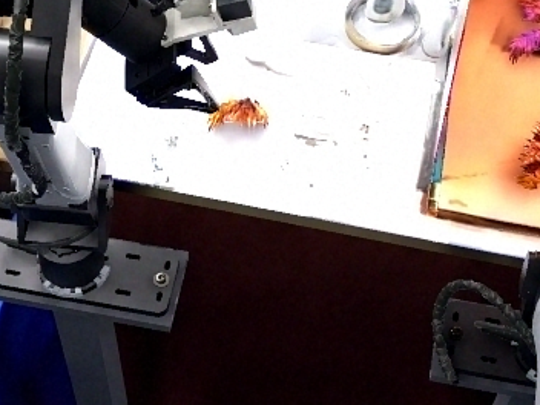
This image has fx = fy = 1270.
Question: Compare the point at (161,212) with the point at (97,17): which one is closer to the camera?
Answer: point at (97,17)

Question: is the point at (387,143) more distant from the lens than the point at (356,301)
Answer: Nope

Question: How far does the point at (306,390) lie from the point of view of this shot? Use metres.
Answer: 2.00

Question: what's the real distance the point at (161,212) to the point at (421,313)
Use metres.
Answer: 0.47

